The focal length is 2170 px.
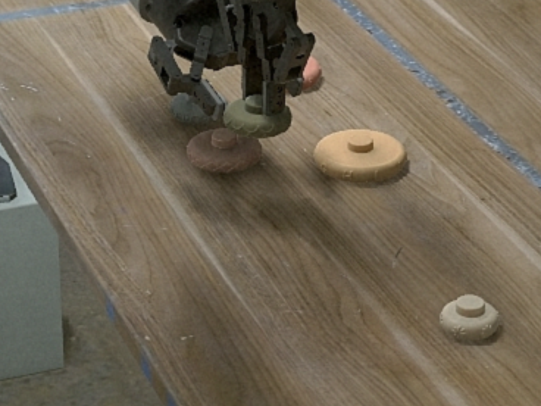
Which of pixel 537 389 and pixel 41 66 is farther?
pixel 41 66

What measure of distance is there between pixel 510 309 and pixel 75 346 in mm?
1637

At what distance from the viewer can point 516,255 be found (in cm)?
205.8

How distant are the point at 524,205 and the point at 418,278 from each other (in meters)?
0.181

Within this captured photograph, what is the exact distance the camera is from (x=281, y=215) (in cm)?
212.3

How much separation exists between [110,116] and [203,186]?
0.601ft

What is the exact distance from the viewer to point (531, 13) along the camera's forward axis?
254.9 cm

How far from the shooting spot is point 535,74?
2406 millimetres

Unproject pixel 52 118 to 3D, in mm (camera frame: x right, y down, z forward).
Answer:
(-231, -89, 2304)

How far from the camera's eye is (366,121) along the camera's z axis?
2.302m

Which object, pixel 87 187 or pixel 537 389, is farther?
pixel 87 187

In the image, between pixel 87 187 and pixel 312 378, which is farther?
pixel 87 187

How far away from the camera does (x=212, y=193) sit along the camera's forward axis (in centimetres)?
216.2

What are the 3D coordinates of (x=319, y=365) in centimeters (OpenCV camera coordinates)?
(4.3, 14.1, 189.1)

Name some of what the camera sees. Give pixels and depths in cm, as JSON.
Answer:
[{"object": "green ring", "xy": [241, 119], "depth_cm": 208.3}, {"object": "small cream ring", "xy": [471, 312], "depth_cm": 192.3}, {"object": "yellow orange ring", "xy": [347, 153], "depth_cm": 219.8}]

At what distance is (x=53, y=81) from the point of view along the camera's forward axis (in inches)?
93.77

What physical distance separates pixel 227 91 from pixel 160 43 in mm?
260

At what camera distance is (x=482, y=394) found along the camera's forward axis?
6.077 ft
